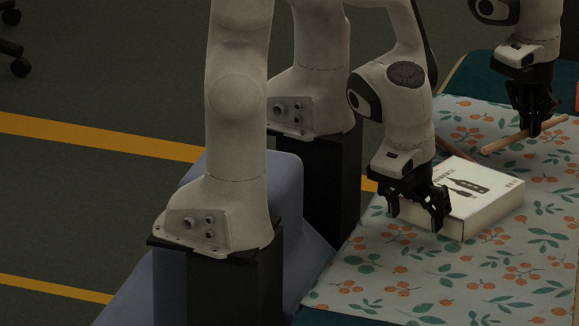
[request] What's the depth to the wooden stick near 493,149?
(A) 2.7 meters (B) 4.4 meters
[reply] B
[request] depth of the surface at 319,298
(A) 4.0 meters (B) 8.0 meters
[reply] A
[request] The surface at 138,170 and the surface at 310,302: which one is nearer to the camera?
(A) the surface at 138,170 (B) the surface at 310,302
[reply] B
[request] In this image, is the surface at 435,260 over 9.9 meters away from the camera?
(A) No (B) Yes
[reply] A
